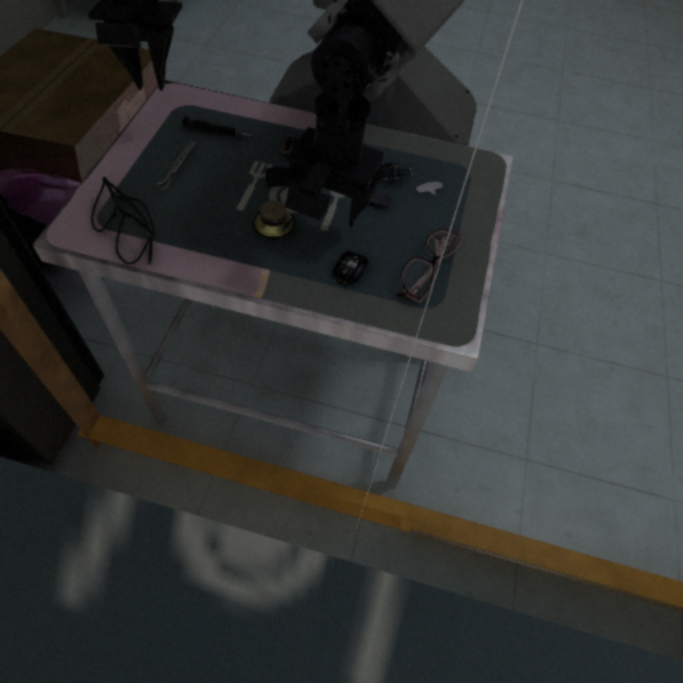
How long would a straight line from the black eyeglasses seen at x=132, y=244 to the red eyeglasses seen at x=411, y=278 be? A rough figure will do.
36 cm
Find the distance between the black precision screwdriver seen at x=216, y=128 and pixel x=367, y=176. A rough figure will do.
34 cm
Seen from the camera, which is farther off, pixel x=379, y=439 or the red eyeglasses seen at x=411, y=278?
pixel x=379, y=439
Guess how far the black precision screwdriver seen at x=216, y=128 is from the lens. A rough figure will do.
87 cm
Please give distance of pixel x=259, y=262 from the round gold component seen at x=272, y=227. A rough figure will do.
5 cm
